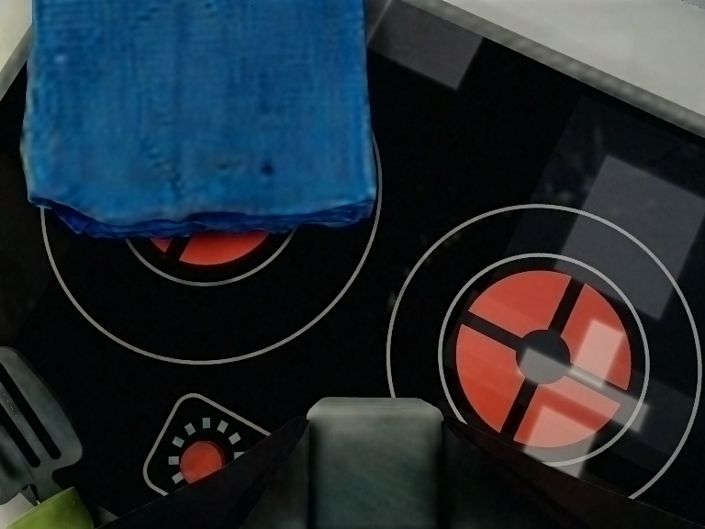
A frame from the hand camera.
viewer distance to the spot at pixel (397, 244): 0.158 m
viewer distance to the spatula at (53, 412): 0.144 m
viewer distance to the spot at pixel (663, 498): 0.145 m
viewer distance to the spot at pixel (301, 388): 0.152 m
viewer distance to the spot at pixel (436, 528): 0.085 m
